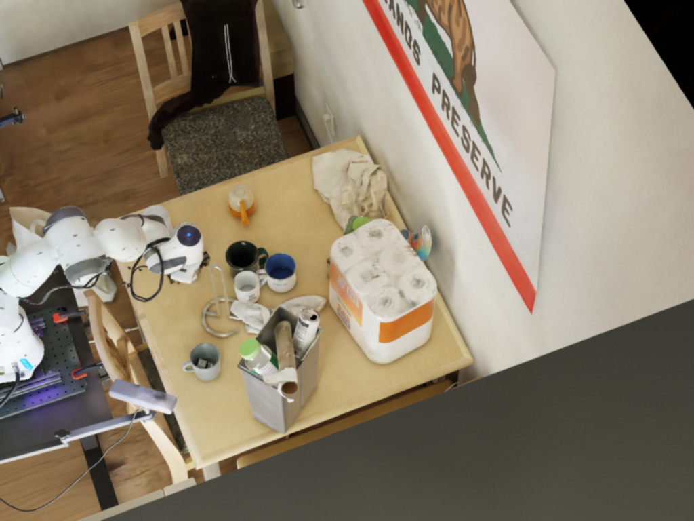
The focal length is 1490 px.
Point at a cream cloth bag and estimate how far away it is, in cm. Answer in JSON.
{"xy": [348, 169], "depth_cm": 475.2}
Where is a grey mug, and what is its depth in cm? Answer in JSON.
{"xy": [203, 352], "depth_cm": 447.9}
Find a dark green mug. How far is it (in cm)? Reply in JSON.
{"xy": [241, 253], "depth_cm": 465.9}
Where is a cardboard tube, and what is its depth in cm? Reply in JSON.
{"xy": [287, 373], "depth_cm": 401.2}
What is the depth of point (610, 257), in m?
3.146
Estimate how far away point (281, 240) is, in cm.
472.4
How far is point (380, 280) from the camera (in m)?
4.306
